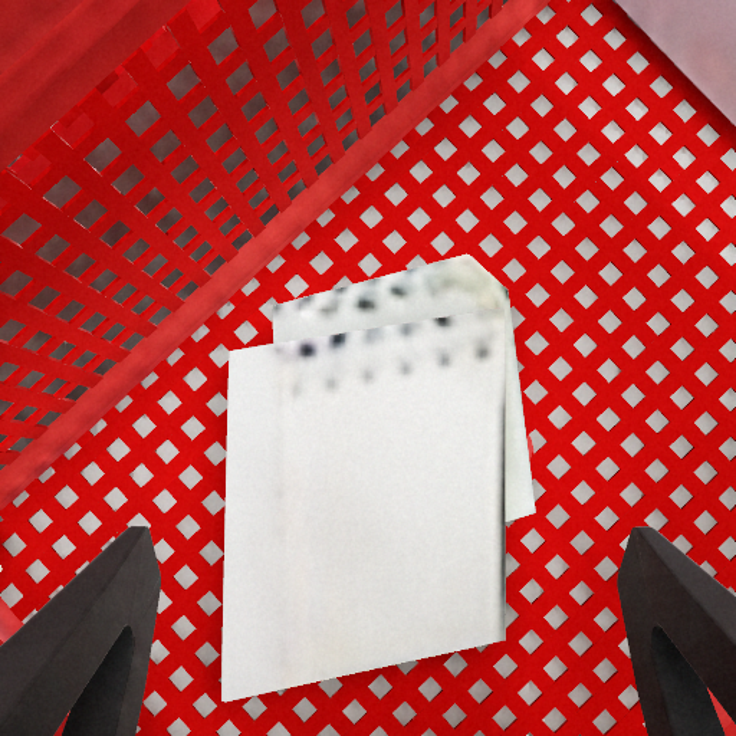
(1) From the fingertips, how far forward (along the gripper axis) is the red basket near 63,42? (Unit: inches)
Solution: 0.6 in
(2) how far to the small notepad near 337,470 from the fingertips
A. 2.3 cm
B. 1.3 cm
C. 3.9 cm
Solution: C
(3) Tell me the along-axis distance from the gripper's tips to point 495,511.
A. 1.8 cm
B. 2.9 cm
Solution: B
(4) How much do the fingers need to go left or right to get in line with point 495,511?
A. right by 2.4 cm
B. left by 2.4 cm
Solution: A
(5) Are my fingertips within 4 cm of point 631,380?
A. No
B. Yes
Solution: A
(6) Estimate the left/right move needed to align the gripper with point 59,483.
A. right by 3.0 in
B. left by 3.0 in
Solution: B
